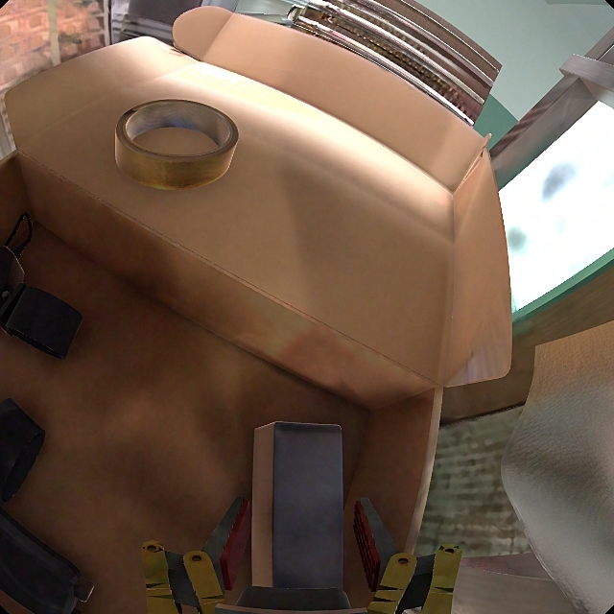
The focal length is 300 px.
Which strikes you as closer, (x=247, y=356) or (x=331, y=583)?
(x=331, y=583)

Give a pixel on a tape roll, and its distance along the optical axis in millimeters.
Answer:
[145,114], 160 millimeters

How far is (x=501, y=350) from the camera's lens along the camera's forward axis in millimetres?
121

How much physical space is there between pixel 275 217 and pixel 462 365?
0.501 ft

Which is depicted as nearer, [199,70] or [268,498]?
[268,498]

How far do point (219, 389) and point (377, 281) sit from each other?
0.133m

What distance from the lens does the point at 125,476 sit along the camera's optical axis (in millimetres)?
140

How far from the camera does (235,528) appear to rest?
111mm

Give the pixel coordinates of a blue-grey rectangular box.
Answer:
(301, 547)

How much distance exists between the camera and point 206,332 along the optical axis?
211 mm

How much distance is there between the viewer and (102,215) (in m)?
0.144

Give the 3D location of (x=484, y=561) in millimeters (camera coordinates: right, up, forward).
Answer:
(134, -191, 133)

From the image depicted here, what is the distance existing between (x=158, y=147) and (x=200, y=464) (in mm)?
223

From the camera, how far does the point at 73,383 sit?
0.150 metres

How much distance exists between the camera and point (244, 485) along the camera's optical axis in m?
0.169

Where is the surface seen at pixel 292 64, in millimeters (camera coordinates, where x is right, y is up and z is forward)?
(-17, 283, 264)

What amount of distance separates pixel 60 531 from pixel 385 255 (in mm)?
300

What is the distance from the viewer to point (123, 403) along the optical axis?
0.528 ft

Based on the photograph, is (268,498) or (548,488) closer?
(548,488)
